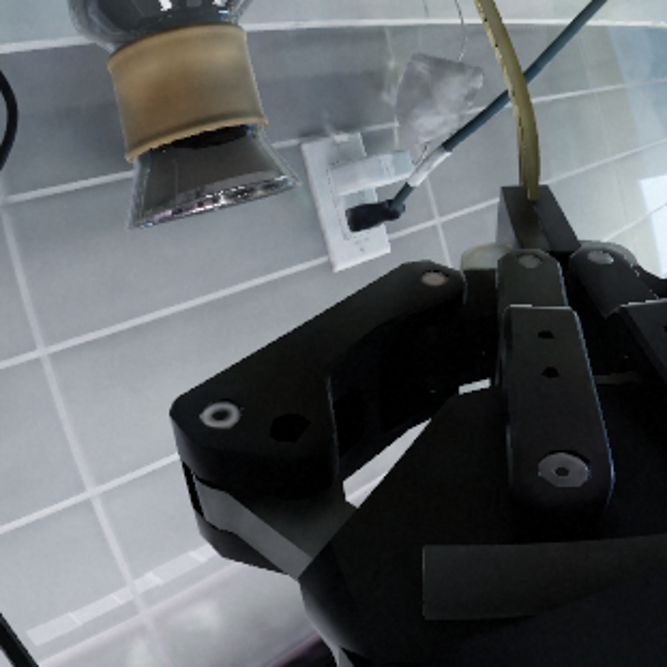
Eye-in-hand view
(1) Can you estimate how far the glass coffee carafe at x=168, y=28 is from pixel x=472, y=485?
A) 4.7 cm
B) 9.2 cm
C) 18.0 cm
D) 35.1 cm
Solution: D) 35.1 cm
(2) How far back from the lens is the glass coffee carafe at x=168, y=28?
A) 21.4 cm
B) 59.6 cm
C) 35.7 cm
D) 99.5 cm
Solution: C) 35.7 cm
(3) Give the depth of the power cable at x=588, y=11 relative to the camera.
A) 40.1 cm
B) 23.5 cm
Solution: A) 40.1 cm
